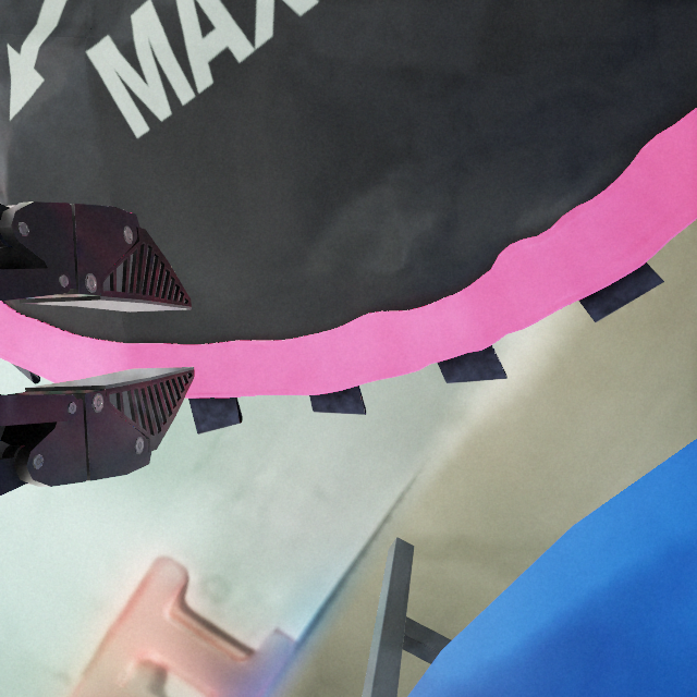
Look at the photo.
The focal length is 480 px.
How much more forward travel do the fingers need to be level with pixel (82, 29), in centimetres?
3.0 cm
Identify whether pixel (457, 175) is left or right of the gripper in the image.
Right
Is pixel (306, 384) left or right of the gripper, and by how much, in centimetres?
Right 4.8 cm
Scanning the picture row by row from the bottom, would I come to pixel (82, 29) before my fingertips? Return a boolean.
False
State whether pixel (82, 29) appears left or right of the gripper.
Left
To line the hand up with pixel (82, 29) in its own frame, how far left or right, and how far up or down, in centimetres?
Left 5.0 cm and up 14.6 cm
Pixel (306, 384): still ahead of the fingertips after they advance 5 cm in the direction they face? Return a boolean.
True
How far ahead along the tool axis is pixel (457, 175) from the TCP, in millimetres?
37 mm
